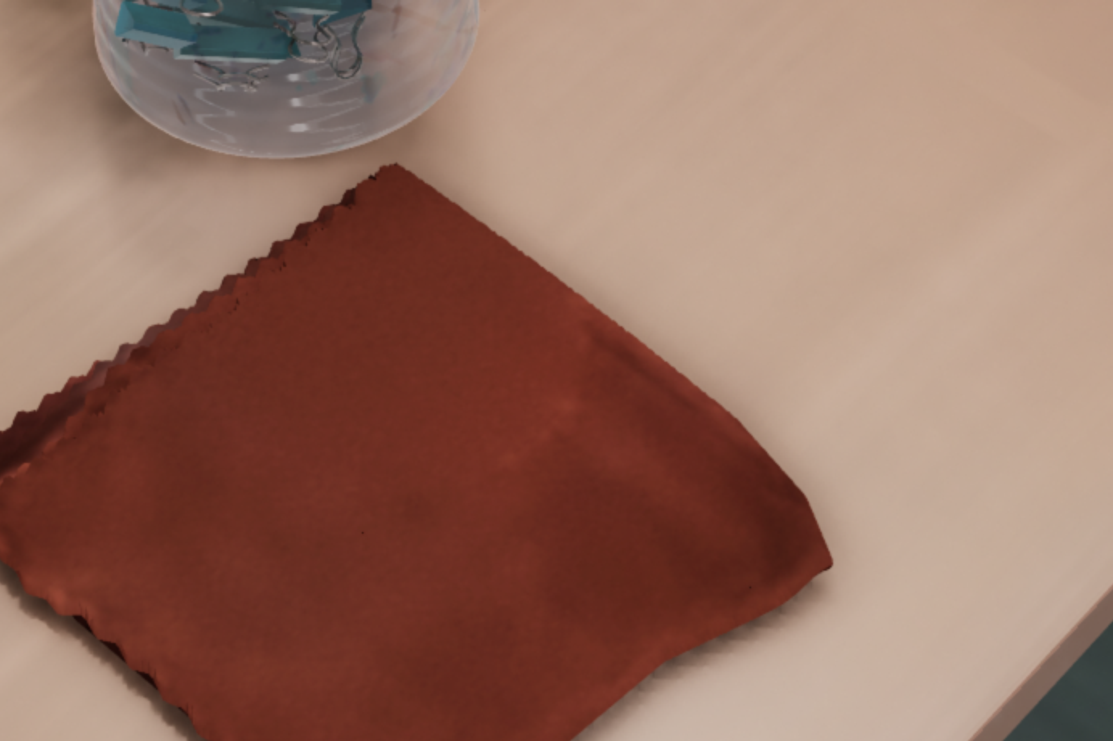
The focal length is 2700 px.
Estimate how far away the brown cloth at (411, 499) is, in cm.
66.7
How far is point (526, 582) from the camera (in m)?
0.626
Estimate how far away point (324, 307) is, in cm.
67.1
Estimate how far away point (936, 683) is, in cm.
61.8
